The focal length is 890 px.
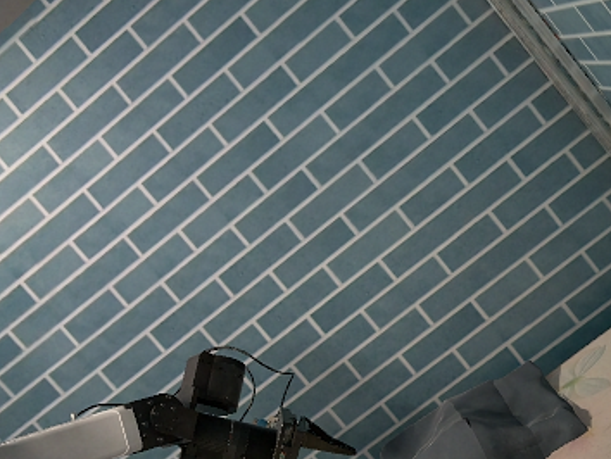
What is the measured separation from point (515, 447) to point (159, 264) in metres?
0.517

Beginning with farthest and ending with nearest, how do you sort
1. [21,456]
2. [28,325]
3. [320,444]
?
[28,325] > [320,444] > [21,456]

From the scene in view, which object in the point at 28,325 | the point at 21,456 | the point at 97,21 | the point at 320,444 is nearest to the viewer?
the point at 21,456

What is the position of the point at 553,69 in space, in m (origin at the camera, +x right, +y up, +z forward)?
(0.310, 0.200, 1.126)

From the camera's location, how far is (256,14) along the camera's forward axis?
3.753ft

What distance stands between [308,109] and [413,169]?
0.527ft

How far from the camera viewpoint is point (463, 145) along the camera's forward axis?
1175mm

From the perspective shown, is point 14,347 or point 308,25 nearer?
point 308,25

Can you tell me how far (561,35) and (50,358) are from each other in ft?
2.630

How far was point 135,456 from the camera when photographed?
1.258 metres

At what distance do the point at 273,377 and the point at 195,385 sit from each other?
18.6 centimetres

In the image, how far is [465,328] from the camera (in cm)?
121.9

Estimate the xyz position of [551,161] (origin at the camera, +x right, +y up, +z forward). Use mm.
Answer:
(323, 90, 1179)

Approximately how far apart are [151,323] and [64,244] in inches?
6.33

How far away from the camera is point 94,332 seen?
1223 millimetres

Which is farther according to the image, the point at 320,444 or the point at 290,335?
the point at 290,335

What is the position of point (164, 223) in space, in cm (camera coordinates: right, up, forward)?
(-19.0, 0.8, 119.3)

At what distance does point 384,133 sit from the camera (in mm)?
1172

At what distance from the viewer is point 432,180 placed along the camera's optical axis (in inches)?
46.55

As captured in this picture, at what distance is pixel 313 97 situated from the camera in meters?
1.163

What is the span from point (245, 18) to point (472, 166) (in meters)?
0.354

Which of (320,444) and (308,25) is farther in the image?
(308,25)

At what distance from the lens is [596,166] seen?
1.181 m
